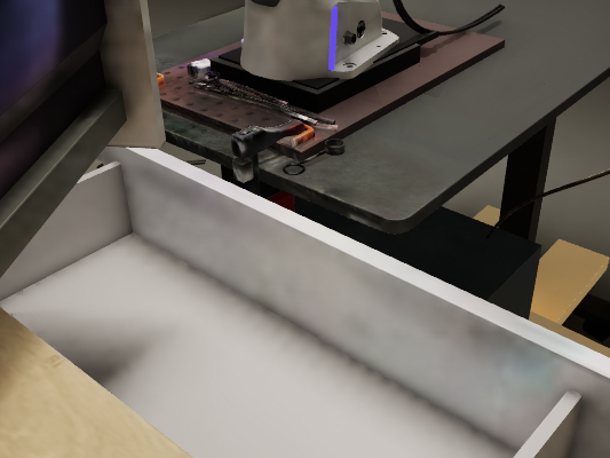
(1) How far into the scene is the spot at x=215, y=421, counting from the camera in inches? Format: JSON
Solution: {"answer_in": 24.9}
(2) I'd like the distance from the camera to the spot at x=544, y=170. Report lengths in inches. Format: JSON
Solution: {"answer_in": 69.0}
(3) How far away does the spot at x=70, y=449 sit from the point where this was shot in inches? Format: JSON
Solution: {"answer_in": 16.9}
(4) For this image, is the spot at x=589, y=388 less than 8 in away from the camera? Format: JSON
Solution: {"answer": false}
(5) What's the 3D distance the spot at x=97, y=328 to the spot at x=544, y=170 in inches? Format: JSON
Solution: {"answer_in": 50.6}
